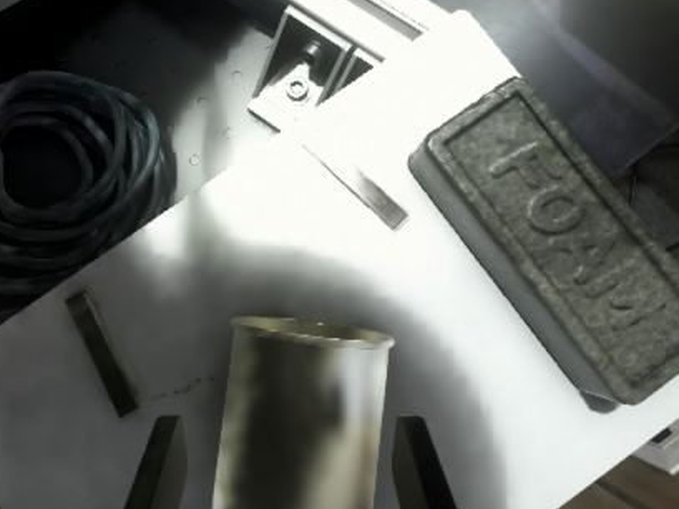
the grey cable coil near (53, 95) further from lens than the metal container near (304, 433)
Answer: yes
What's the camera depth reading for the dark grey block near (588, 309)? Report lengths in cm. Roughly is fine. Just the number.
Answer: 17
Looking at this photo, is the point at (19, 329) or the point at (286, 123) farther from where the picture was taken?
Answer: point at (286, 123)
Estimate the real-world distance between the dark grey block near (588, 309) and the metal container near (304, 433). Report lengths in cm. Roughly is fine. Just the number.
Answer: 12
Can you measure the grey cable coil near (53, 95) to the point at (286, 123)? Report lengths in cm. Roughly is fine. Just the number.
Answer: 14
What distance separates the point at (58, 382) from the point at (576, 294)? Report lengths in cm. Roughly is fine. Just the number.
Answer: 22
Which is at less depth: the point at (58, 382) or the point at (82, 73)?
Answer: point at (58, 382)
